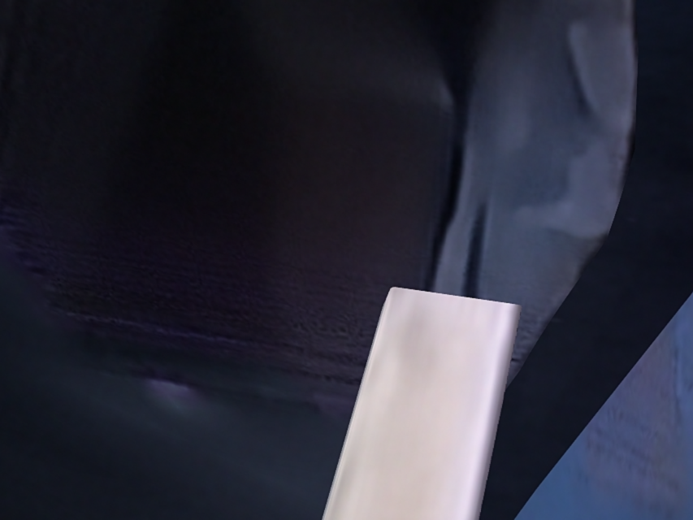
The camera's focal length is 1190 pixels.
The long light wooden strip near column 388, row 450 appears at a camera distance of twenty-two centimetres.
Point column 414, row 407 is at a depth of twenty-three centimetres.
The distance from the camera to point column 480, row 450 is twenty-two centimetres.
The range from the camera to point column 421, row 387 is twenty-three centimetres.
